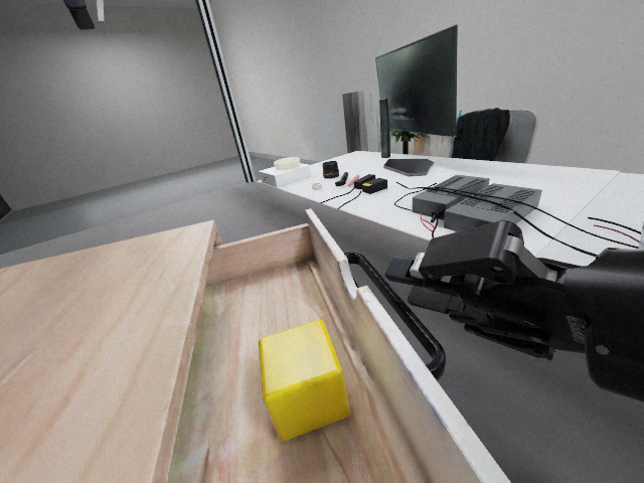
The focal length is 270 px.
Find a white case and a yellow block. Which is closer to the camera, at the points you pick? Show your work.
White case: at (280, 172), depth ≈ 120.3 cm
Yellow block: at (301, 354), depth ≈ 17.7 cm
Depths: 17.7 < 120.3
Closer: yellow block
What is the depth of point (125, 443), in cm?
11.4
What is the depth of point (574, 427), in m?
0.265
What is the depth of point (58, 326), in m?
0.192
